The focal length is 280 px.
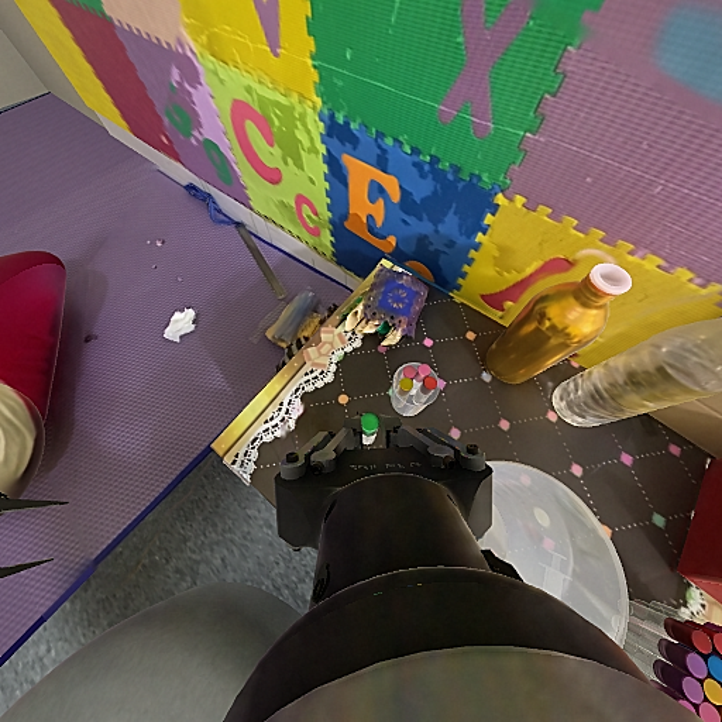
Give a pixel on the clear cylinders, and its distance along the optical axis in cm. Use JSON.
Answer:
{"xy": [659, 619], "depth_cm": 26.0}

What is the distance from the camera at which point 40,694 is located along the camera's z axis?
0.283 m

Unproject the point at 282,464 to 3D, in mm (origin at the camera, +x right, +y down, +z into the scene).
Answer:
(-32, 43, 113)

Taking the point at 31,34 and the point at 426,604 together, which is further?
the point at 31,34

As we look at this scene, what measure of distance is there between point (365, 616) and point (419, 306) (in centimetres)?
43.7

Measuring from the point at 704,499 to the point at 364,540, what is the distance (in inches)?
20.28

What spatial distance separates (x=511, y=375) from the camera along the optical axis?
382mm

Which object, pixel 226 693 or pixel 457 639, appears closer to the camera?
pixel 457 639

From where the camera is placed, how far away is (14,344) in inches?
23.86

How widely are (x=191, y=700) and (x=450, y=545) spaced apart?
40.5 centimetres

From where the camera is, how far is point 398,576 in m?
0.041

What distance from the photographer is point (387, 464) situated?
123 millimetres

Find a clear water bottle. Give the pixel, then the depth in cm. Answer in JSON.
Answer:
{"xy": [626, 378], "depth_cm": 28.1}

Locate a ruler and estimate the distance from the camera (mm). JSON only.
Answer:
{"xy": [270, 279], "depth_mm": 801}

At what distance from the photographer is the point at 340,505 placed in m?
0.085

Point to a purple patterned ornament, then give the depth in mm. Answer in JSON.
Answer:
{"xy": [395, 292], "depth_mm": 435}

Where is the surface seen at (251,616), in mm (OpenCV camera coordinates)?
(-145, 338, 364)

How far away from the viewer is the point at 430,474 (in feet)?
0.372

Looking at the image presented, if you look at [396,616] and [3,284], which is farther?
[3,284]

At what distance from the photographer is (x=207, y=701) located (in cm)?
27.1

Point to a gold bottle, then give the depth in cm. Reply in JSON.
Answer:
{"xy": [532, 341], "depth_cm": 31.1}
